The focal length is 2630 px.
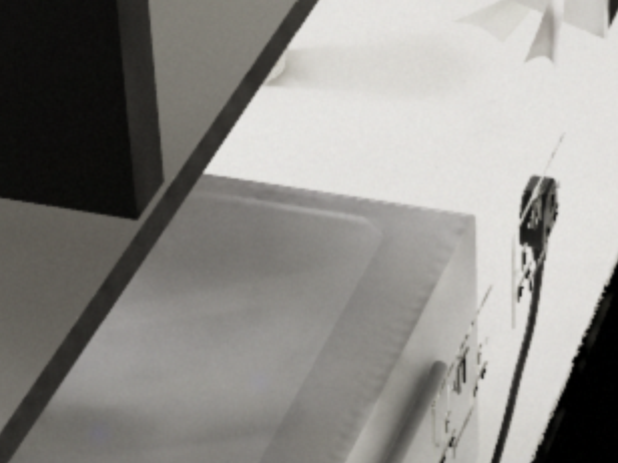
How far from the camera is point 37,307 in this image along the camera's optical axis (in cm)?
112.3

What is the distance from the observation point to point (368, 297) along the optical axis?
1834mm

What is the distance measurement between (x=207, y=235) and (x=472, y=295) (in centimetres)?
20.5

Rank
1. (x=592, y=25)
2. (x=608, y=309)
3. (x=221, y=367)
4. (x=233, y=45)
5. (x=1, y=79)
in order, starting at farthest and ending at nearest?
(x=608, y=309)
(x=592, y=25)
(x=221, y=367)
(x=233, y=45)
(x=1, y=79)

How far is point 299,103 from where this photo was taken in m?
2.54

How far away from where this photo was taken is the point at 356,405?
1.74 metres

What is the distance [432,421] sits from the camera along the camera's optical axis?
1753 mm

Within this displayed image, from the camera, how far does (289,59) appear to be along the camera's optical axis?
260.4 cm

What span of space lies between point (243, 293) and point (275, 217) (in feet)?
0.31

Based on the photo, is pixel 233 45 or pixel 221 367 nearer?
pixel 233 45

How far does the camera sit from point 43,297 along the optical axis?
3.704 feet

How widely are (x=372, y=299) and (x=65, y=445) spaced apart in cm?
25.2

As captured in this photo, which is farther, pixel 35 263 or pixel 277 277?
pixel 277 277

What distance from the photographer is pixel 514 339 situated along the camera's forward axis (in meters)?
2.21

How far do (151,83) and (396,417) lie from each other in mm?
679

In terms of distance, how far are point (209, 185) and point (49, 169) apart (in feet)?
2.61

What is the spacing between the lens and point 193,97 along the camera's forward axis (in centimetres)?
125.8

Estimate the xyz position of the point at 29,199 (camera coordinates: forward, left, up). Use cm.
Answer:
(117.8, 12.5, 1.4)

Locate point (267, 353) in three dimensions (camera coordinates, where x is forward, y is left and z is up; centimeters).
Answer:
(178.5, 2.8, -8.3)

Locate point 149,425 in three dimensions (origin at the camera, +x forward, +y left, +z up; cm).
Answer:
(172.7, 10.5, -12.8)

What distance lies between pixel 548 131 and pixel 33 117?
4.495 feet

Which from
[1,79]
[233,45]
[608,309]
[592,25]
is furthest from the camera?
[608,309]

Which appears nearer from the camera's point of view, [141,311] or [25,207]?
[25,207]
